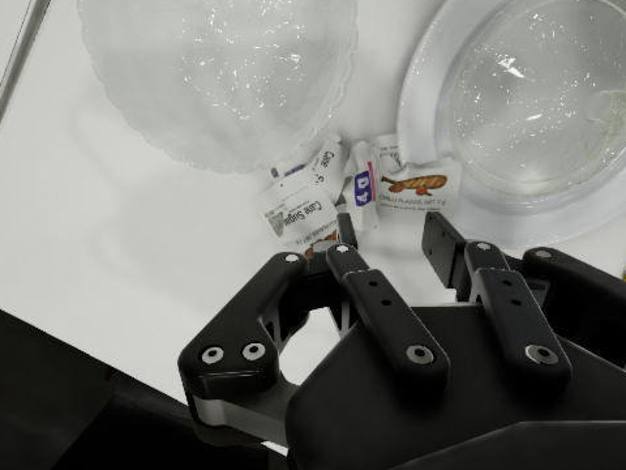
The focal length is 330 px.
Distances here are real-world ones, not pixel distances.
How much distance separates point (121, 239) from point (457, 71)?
264mm

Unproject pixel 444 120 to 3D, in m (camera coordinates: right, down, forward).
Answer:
(0.085, -0.074, 0.212)

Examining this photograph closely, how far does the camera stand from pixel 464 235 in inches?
9.29

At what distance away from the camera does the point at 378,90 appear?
8.13 inches

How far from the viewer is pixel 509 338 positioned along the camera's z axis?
0.075 m

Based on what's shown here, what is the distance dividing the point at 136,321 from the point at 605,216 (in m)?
0.377

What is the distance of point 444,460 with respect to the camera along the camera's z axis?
1.54 inches

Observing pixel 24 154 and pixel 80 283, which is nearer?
pixel 24 154

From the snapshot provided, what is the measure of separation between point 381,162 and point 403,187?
0.072 feet

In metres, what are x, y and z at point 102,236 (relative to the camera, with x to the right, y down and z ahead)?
(-0.164, 0.001, 0.253)

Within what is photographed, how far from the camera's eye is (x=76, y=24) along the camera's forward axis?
0.190 metres

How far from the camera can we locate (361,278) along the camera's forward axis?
0.318 ft

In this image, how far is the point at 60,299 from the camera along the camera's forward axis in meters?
0.280

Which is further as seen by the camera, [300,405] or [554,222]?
[554,222]

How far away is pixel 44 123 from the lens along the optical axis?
0.215 metres

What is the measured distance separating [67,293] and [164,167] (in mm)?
151

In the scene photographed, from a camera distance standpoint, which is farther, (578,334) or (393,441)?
(578,334)
